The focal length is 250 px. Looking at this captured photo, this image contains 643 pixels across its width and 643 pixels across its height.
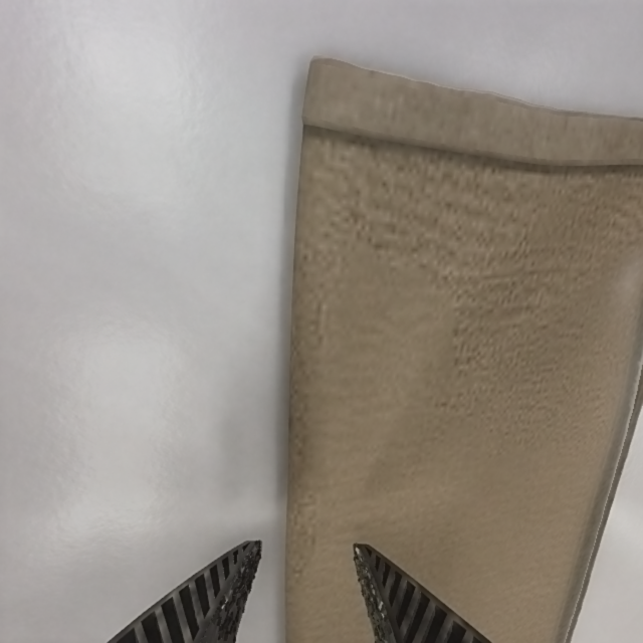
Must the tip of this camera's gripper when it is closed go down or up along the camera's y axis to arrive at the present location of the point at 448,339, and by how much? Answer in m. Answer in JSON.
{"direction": "up", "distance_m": 0.062}

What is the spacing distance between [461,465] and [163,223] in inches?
5.21

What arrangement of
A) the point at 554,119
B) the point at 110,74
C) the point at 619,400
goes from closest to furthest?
the point at 110,74
the point at 554,119
the point at 619,400

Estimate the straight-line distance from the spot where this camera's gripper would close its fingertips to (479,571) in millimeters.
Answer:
99

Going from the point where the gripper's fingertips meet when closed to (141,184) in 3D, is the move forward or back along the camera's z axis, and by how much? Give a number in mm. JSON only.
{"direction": "back", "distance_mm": 18}

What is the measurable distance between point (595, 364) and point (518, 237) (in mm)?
68

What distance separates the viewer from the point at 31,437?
0.069 m

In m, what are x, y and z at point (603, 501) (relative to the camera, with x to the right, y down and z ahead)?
(0.142, 0.091, 0.126)

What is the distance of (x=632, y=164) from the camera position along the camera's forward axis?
86 millimetres

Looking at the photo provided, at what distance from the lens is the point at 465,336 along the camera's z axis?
8.6 cm

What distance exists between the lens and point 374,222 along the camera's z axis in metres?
0.071

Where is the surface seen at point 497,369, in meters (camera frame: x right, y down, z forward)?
(0.065, 0.018, 0.092)

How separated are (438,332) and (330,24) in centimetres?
9.0

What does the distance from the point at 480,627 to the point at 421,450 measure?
0.392 ft

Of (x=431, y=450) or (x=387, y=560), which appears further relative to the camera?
(x=431, y=450)

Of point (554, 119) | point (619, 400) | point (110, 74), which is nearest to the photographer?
point (110, 74)

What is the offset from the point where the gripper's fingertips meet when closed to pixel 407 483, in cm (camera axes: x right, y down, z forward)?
(3.7, -0.6, 1.5)

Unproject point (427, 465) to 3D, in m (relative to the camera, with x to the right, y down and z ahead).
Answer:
(0.040, 0.055, 0.095)

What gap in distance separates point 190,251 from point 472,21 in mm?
103

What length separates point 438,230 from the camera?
7.7cm

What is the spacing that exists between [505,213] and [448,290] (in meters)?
0.031

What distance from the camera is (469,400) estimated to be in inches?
3.64

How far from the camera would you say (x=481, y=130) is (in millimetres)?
73

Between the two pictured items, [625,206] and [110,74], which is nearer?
[110,74]

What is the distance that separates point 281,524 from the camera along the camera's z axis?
3.65 inches

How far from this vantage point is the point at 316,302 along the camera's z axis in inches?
2.84

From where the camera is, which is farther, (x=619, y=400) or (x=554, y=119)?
(x=619, y=400)
